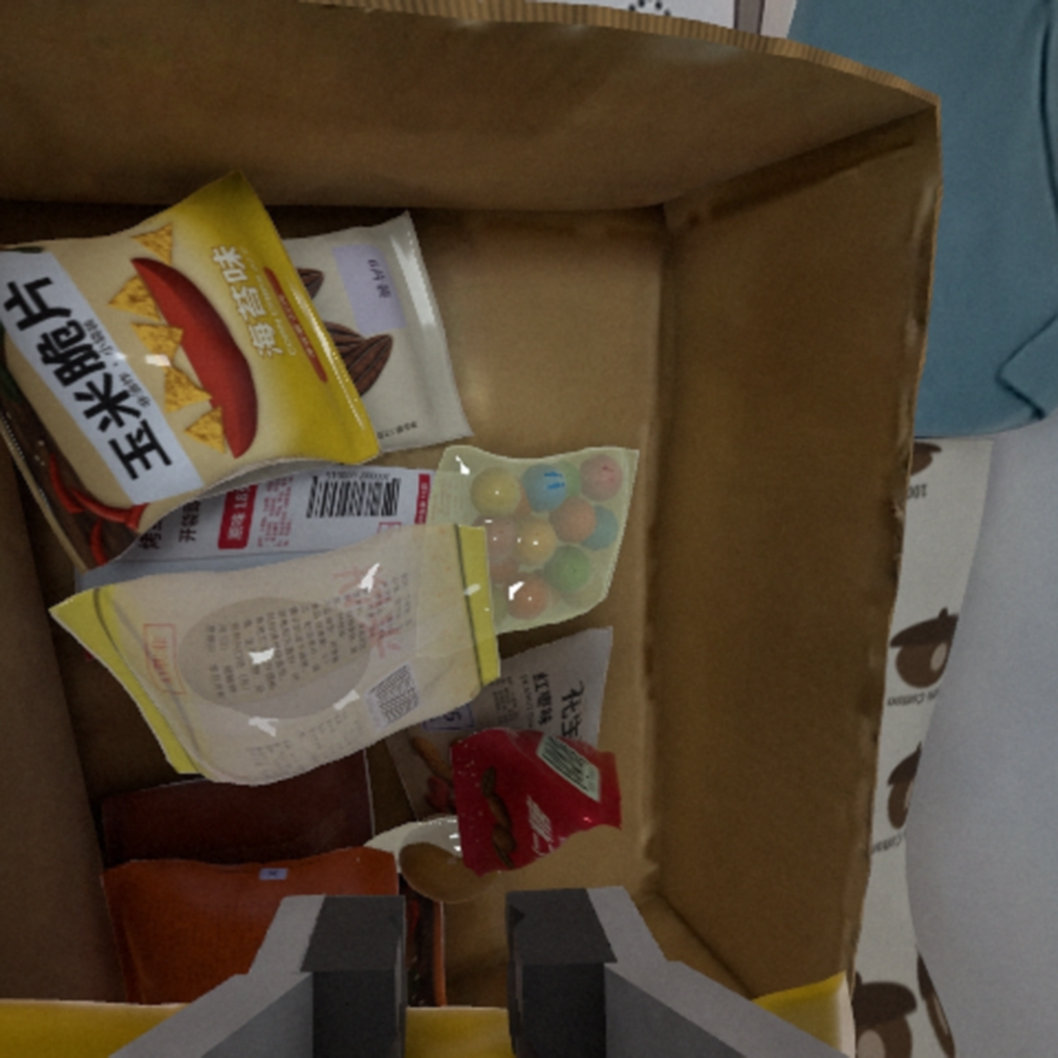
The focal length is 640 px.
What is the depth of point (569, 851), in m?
0.309
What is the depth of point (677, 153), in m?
0.196
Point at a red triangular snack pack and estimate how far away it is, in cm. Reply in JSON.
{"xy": [534, 772], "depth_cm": 22.5}
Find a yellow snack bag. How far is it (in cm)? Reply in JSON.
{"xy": [65, 369], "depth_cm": 14.4}
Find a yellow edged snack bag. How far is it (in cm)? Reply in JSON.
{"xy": [347, 644], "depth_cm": 19.7}
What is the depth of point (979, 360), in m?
0.747
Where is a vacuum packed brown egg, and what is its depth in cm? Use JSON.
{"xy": [413, 843], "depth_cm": 25.3}
